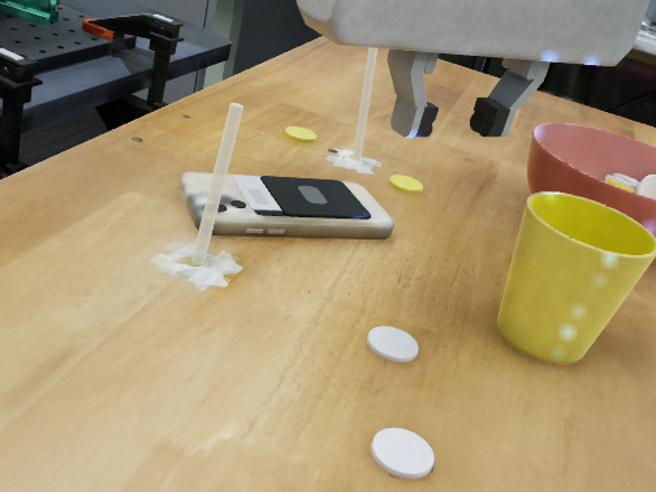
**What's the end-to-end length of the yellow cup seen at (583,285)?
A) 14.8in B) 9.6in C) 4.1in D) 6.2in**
C

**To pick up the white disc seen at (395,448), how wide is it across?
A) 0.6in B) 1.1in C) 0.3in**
B

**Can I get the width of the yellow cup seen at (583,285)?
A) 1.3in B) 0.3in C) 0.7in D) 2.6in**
D

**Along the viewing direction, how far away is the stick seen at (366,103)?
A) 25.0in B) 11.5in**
A

